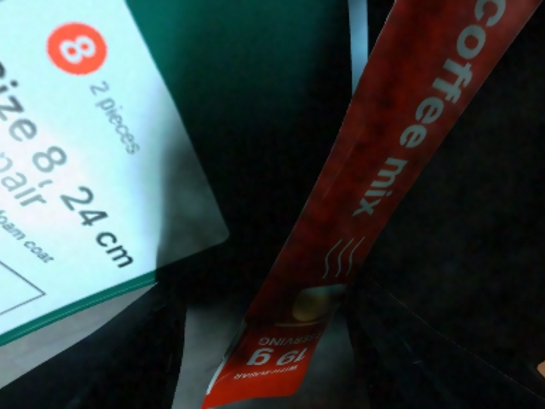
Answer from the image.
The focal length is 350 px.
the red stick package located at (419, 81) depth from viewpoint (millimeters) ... 60
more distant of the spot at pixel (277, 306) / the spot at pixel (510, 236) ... spot at pixel (510, 236)
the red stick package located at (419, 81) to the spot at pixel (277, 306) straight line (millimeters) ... 57
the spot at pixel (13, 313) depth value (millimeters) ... 78
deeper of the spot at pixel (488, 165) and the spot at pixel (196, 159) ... spot at pixel (488, 165)
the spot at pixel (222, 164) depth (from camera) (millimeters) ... 74
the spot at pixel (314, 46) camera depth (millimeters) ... 70
